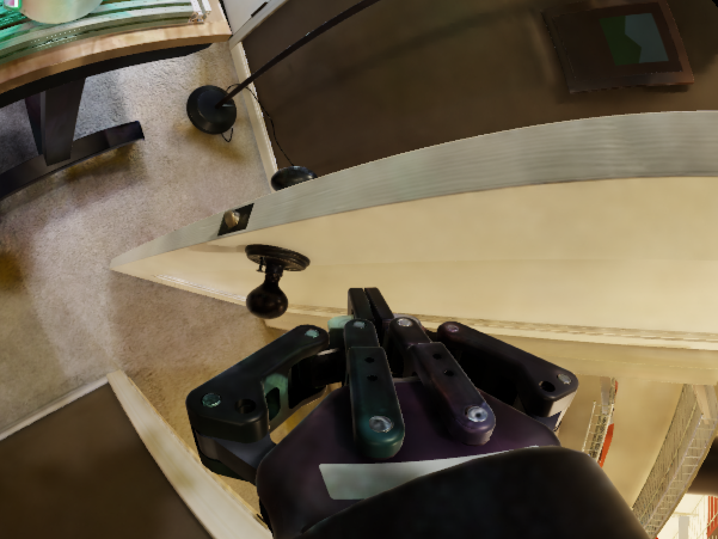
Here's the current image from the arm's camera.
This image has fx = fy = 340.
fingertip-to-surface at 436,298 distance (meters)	0.342
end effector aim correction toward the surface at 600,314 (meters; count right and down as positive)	0.364, 0.090
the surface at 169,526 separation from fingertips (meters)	0.431
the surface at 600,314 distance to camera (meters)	0.344
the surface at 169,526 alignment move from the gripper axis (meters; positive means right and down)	-0.223, 0.364
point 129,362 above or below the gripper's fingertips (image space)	below
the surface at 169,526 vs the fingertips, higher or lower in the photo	lower
